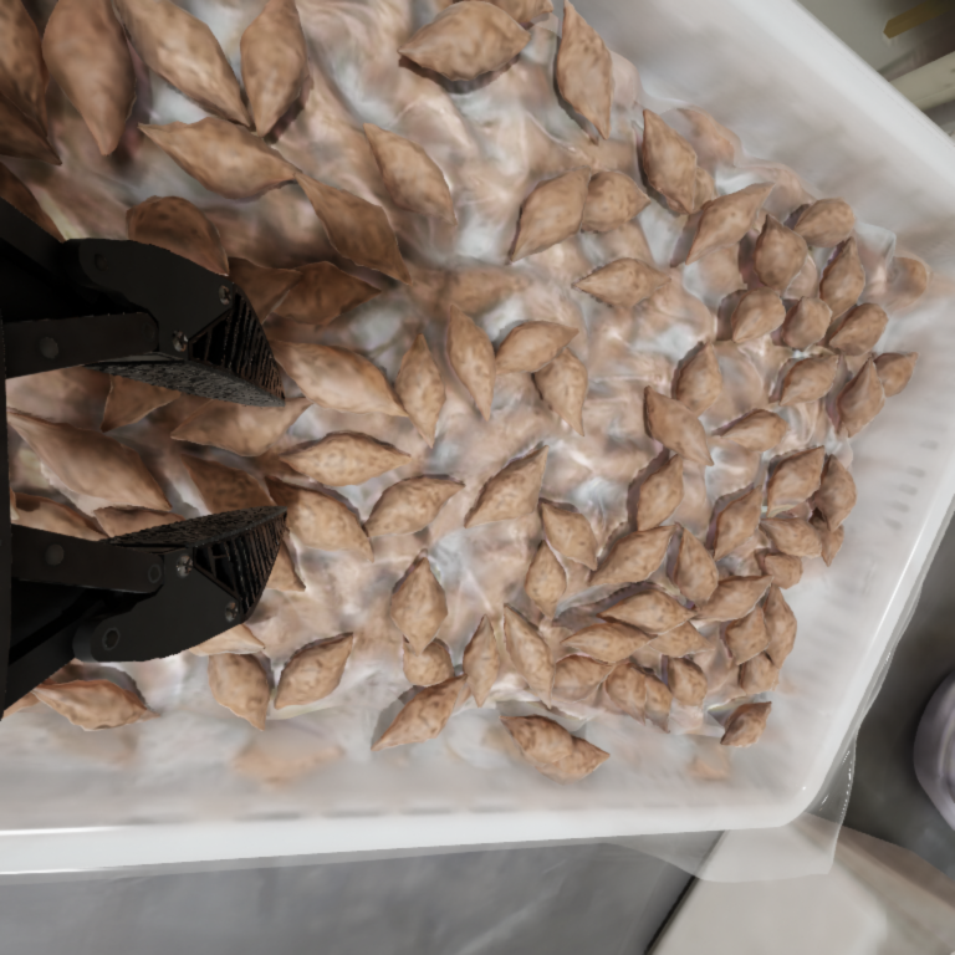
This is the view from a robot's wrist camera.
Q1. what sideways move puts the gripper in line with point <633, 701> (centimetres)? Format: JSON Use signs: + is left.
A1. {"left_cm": -16}

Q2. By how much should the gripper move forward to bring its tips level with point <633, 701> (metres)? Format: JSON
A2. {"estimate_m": 0.14}

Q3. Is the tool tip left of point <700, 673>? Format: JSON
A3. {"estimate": true}

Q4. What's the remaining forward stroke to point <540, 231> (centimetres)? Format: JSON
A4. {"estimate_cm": 5}

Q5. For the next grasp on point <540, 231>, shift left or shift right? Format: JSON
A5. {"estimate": "right"}

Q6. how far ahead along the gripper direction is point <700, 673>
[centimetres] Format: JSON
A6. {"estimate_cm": 16}

